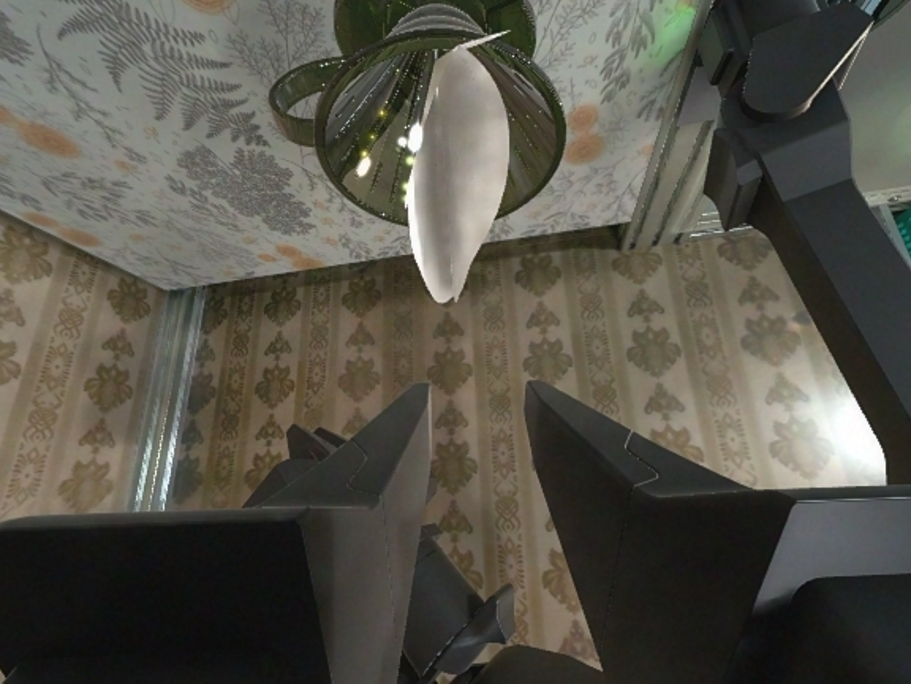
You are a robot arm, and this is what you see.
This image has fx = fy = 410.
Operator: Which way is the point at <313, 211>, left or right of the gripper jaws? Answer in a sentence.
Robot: The answer is left.
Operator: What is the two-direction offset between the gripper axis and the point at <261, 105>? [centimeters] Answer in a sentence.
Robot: Shift 15.9 cm left and 10.6 cm up.
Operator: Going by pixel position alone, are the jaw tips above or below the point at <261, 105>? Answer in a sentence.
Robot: The jaw tips appear below the point at <261, 105> in the photo.
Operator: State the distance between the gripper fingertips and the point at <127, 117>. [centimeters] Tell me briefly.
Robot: Around 43.2 cm, I'd say.
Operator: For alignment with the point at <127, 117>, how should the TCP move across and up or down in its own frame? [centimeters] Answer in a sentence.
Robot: Move 27.6 cm left and 9.7 cm up.
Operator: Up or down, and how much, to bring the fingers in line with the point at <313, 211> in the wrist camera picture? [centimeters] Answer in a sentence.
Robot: You need 1.2 cm up.
